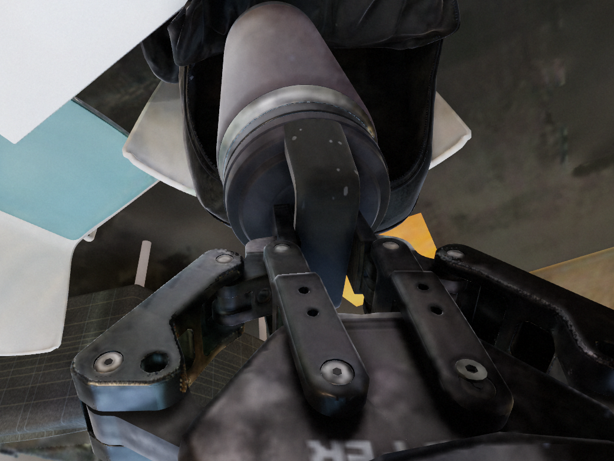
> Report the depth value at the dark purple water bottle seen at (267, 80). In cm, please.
Roughly 19.4 cm from the viewpoint.
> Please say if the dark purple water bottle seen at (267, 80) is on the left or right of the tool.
Looks like left.
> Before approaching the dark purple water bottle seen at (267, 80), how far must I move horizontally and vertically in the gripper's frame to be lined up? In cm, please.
It's 1.6 cm left and 5.3 cm up.
